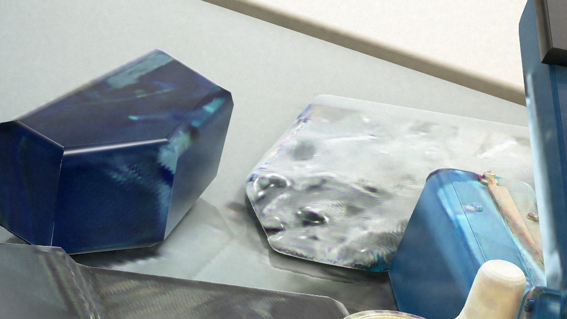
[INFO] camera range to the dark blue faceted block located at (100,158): 27.2 inches
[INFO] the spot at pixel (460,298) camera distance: 25.8 inches
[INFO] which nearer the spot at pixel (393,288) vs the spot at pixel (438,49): the spot at pixel (393,288)
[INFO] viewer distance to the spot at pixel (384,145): 35.4 inches
